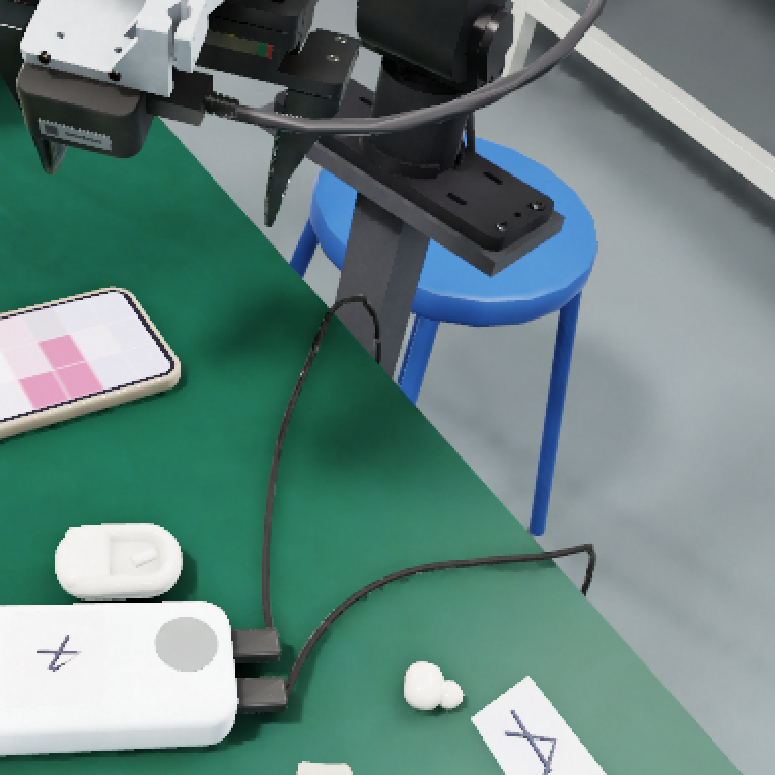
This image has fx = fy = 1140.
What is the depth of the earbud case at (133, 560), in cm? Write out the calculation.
Physical span ≈ 5.5 cm
Opposite edges: (55, 564), (180, 559)
Span in pixels = √((180 − 55)² + (564 − 559)²) = 125 px
Depth = focal length × physical span / span in pixels = 1140 × 5.5 / 125 = 50.2 cm
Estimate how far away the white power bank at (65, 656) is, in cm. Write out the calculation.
Physical span ≈ 6.1 cm
Opposite edges: (63, 604), (70, 752)
Span in pixels = √((70 − 63)² + (752 − 604)²) = 148 px
Depth = focal length × physical span / span in pixels = 1140 × 6.1 / 148 = 47.0 cm
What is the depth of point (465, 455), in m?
1.649
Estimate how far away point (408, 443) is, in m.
0.616
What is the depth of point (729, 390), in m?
1.834
